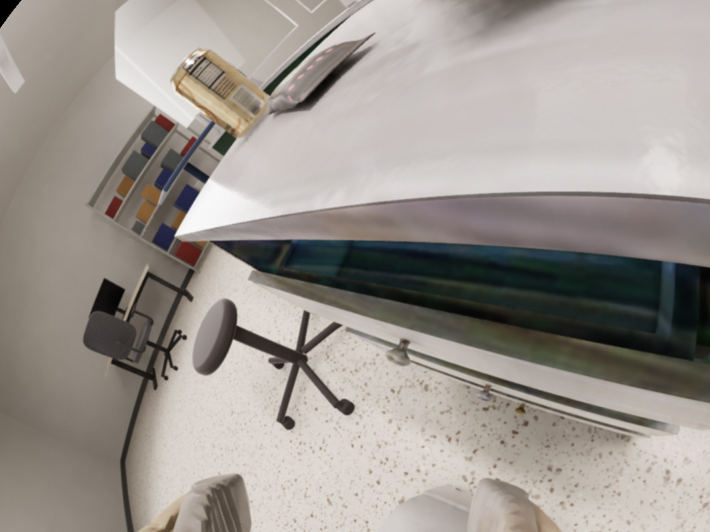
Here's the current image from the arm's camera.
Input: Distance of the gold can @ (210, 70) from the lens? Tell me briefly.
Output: I'd say 26.7 cm.
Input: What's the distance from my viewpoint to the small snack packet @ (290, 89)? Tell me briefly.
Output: 18.9 cm, roughly.
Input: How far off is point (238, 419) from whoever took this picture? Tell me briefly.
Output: 158.6 cm or so.
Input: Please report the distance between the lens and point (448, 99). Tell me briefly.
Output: I'd estimate 6.7 cm.
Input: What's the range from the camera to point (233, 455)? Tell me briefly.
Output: Its depth is about 145.2 cm.
